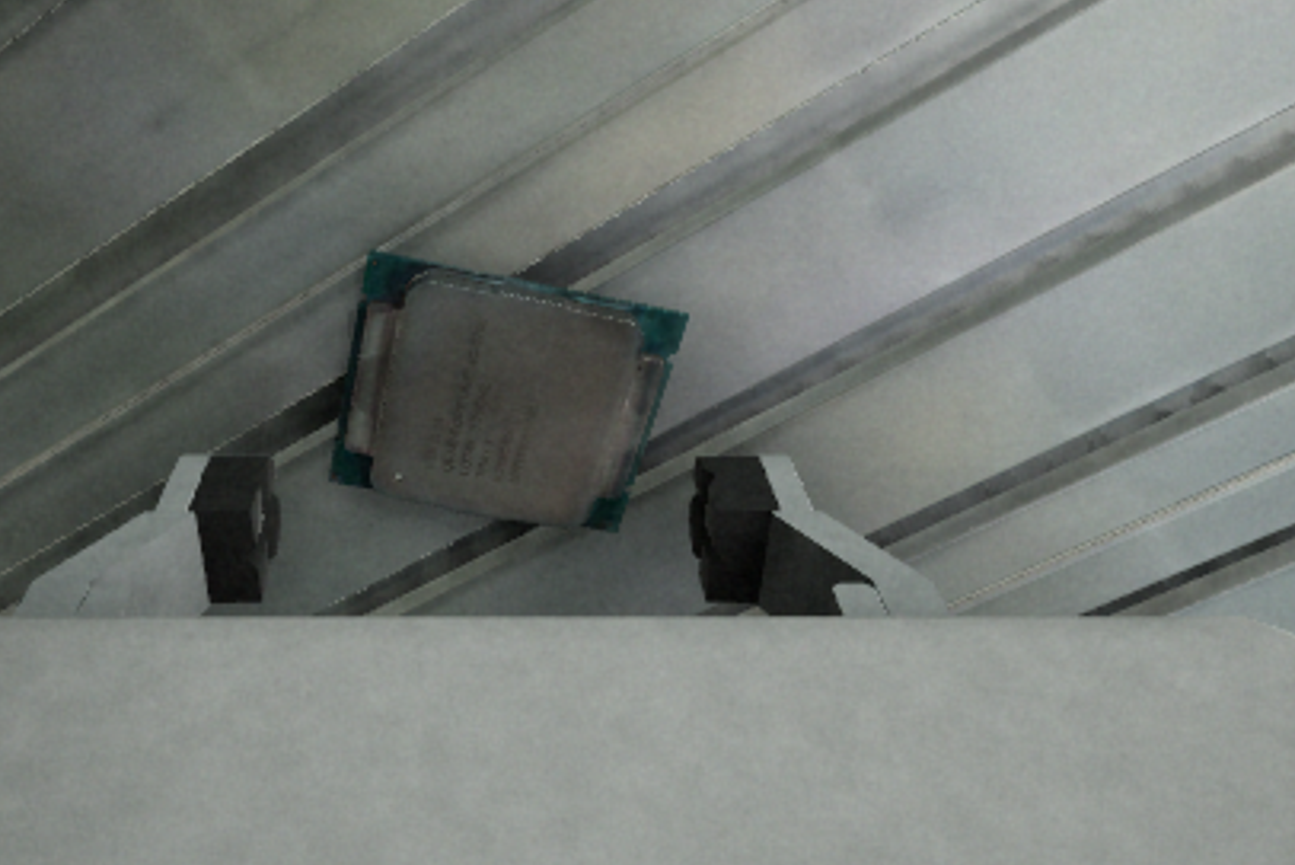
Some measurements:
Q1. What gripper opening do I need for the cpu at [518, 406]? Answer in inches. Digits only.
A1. 2.0

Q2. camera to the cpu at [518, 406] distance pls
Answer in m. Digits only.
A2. 0.174

